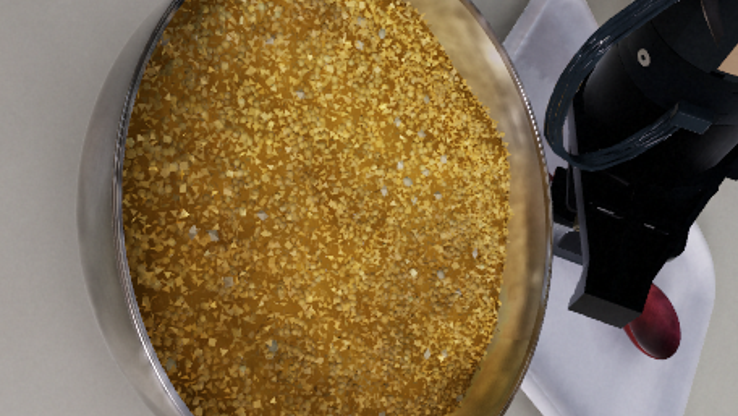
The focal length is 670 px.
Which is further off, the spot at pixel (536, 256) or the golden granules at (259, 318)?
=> That's the spot at pixel (536, 256).
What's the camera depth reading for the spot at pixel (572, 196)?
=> That's 0.255 m.
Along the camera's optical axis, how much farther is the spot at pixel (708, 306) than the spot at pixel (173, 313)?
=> By about 0.304 m.
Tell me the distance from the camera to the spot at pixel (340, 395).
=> It's 0.178 m away.
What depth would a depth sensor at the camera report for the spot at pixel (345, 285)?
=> 0.181 m, roughly.
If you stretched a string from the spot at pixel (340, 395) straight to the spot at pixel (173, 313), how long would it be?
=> Estimated: 0.053 m.
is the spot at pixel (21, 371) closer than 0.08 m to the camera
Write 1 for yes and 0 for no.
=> 0
